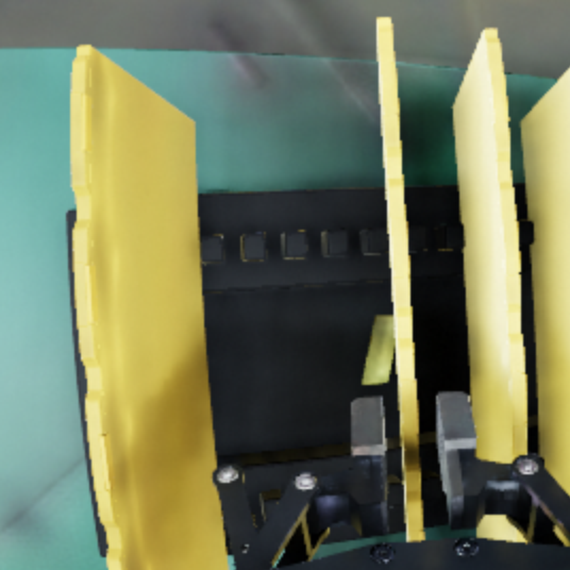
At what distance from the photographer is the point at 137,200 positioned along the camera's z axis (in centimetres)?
20.8

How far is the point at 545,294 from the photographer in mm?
274

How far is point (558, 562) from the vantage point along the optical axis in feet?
0.385

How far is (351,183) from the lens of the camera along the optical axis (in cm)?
31.2

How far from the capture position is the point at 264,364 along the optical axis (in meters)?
0.304

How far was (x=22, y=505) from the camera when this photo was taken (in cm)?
29.3

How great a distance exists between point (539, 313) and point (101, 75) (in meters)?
0.206

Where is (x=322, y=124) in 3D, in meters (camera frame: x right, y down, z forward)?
(0.016, -0.073, 0.310)

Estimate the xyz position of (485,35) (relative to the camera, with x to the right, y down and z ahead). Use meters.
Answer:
(0.058, -0.073, 0.189)

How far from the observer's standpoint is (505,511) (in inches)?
5.95

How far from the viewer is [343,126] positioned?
0.311 metres
